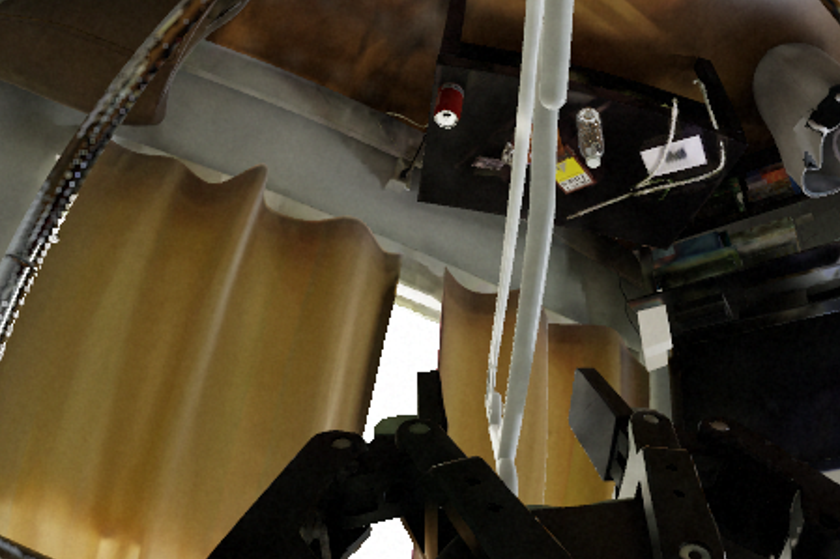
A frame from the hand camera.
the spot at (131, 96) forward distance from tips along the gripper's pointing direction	0.190 m.
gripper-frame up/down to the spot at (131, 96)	0.143 m up.
